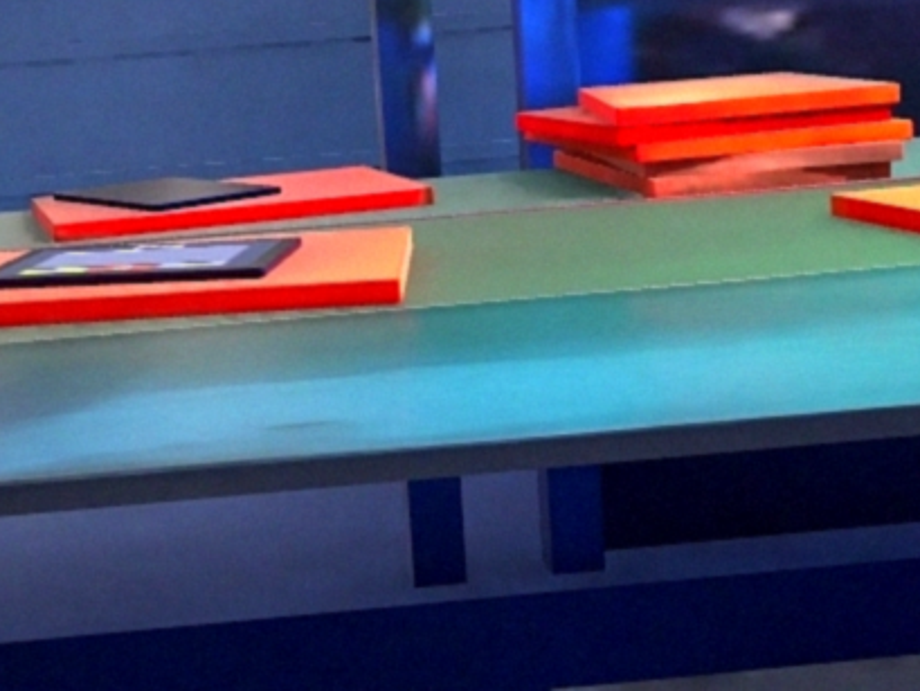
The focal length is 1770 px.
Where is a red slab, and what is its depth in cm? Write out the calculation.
Pixel: (795, 138)
Edge pixels: (562, 147), (912, 136)
Size in pixels = √((912 - 562)² + (147 - 136)²) = 350 px
True size ≈ 38.8 cm
Distance from the camera = focal length × true size / size in pixels = 1770 × 38.8 / 350 = 196.2 cm
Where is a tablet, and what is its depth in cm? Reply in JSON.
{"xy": [46, 275], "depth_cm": 143.1}
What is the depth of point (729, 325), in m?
1.185
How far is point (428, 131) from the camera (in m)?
2.562
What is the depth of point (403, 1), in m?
2.534
